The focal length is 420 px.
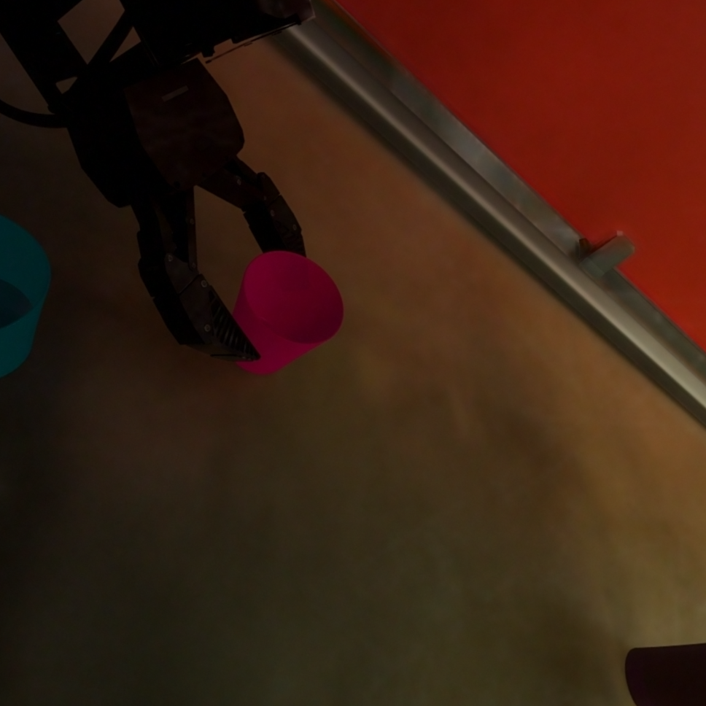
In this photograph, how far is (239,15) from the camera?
18.0 centimetres

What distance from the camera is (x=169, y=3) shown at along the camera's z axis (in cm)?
19.1

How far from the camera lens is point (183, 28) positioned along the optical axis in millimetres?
197

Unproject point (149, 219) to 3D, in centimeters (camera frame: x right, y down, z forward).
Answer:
(-11.7, -8.0, 24.3)

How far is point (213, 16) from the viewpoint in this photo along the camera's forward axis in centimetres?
18.4

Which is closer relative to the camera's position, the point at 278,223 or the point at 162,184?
the point at 162,184

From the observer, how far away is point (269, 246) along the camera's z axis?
0.341 metres

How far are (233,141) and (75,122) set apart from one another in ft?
0.279

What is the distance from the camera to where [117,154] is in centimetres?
22.3

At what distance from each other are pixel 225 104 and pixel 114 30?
0.217 feet

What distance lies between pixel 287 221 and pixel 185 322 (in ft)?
0.421

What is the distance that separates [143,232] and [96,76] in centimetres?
8.4

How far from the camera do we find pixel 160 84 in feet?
0.723

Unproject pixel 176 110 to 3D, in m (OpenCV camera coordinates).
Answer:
(-0.097, -0.136, 0.229)

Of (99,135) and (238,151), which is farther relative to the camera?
(238,151)

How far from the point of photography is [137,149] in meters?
0.214

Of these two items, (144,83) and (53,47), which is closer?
(144,83)
